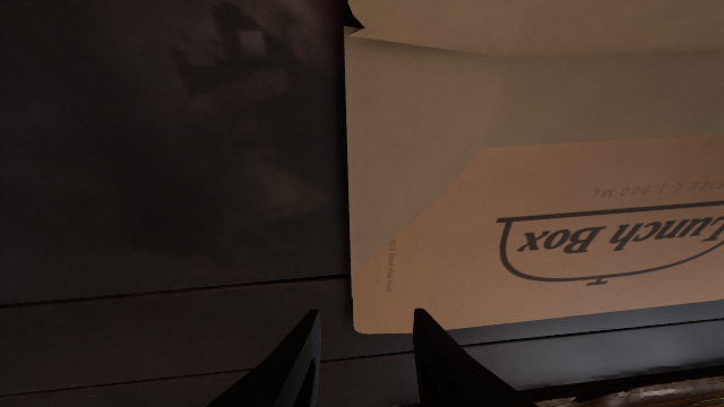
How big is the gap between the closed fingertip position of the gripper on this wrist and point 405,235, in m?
0.043

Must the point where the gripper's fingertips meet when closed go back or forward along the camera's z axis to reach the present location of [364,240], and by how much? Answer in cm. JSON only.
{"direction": "forward", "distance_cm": 2.6}

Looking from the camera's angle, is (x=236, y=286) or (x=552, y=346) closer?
(x=236, y=286)

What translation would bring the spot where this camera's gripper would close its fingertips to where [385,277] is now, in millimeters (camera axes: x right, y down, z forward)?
(9, -6, 43)

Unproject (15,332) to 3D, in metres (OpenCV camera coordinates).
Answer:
(-0.167, 0.062, 0.156)

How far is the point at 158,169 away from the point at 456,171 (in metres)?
0.106

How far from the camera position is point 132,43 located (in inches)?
3.43

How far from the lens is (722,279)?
0.193 m

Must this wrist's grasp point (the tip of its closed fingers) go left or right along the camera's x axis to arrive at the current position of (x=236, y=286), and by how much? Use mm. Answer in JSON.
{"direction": "left", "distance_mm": 62}

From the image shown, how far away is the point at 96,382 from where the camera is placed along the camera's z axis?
192mm

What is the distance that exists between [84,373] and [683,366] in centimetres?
46.6

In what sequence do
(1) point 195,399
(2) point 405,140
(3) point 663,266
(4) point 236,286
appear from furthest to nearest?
(1) point 195,399 → (3) point 663,266 → (4) point 236,286 → (2) point 405,140

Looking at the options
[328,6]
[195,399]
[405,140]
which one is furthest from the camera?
[195,399]

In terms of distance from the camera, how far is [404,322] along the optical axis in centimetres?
18.1

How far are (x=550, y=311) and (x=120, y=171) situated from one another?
22.3 centimetres

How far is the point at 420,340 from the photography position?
9.8cm

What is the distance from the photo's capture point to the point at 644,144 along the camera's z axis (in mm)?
126

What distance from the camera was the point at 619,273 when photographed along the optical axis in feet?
0.578

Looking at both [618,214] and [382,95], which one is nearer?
[382,95]

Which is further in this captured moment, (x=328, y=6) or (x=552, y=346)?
(x=552, y=346)

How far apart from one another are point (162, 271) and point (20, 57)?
0.089m

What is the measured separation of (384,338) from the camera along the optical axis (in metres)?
0.199

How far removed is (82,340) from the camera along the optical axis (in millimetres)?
166

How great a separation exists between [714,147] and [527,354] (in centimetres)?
17.2

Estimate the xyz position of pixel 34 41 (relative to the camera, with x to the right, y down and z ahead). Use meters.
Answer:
(-0.086, -0.042, 0.084)

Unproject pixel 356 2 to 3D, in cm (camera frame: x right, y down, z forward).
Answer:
(-0.1, -4.8, 7.6)
